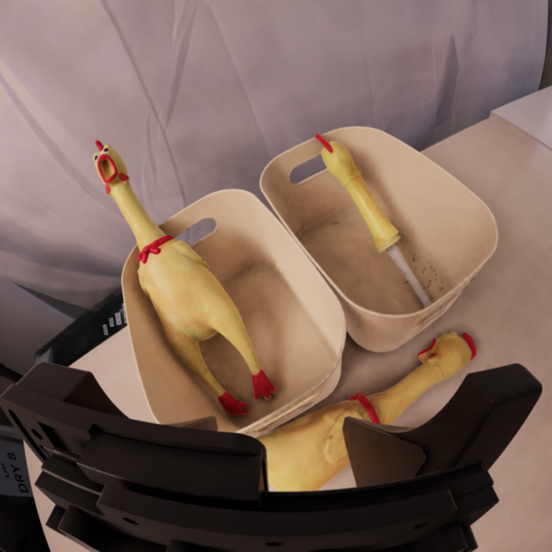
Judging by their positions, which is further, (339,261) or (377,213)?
(339,261)

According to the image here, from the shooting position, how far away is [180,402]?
0.237m

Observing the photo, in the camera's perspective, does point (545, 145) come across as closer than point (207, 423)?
No

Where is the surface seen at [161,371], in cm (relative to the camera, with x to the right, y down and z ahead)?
(-11.2, 9.3, 24.6)

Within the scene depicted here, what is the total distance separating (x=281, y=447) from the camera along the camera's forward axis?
0.208 m

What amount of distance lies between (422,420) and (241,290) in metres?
0.297

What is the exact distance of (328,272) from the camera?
38.0cm

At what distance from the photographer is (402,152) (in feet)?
0.943

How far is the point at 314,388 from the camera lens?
0.173 m

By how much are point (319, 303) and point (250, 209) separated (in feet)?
0.448

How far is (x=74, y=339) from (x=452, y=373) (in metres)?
0.847

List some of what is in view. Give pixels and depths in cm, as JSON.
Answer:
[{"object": "yellow rubber chicken", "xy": [174, 296], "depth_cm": 27.3}]

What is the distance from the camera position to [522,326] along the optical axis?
0.261 metres

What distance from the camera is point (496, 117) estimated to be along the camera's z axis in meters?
0.480

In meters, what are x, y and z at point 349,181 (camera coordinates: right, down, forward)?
(0.085, -0.110, 0.302)

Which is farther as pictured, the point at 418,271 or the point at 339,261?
the point at 339,261

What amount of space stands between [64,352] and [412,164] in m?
0.896

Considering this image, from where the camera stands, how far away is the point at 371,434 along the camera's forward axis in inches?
3.89
